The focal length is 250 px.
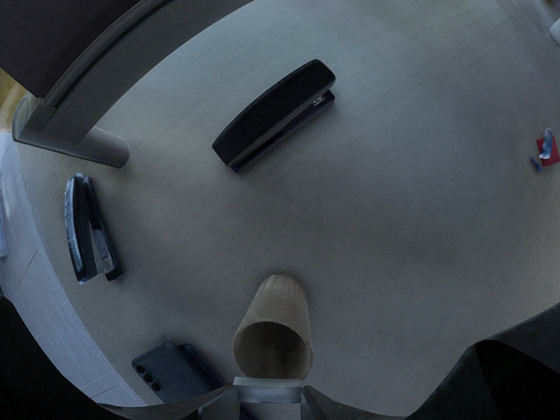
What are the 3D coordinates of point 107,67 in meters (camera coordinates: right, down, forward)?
(-0.122, -0.101, 0.126)

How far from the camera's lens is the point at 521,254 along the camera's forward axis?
214 millimetres

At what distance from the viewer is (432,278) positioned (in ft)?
0.730

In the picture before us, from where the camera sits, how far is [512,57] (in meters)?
0.217

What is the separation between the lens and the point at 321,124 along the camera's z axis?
0.233 meters

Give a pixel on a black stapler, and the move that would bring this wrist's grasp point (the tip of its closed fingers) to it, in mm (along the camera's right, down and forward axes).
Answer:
(94, 242), offset (-198, -43, 126)

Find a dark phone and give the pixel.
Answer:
(200,363)

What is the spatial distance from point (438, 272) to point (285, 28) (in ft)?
1.058

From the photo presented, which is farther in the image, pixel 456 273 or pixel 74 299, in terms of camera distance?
pixel 74 299

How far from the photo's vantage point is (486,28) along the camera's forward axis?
22.0cm

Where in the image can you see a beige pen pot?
(270, 340)

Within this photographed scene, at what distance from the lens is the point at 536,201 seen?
213mm

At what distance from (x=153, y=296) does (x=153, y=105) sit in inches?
8.48

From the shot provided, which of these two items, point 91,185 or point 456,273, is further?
point 91,185

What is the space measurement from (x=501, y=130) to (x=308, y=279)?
30.6 cm

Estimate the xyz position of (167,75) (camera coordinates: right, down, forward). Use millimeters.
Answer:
(-133, -159, 244)

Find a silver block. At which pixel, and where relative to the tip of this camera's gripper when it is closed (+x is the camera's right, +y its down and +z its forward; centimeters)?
(250, 385), offset (-0.7, -0.2, -0.4)

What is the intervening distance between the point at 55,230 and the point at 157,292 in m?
0.194

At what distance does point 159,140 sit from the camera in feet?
0.795

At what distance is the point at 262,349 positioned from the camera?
0.166 metres
